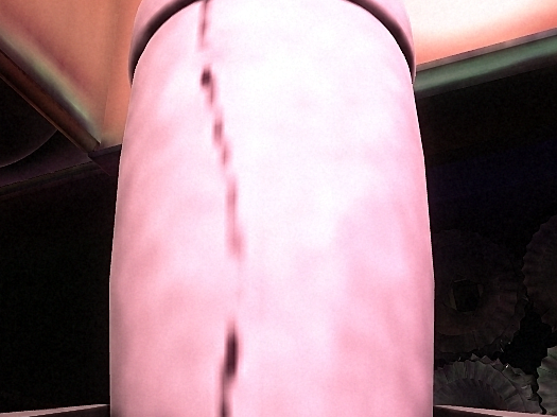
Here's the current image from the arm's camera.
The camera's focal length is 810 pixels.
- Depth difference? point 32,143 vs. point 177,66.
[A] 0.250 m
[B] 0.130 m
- B
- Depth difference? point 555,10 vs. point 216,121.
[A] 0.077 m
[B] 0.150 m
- A
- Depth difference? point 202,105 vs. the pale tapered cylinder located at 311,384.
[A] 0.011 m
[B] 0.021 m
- B
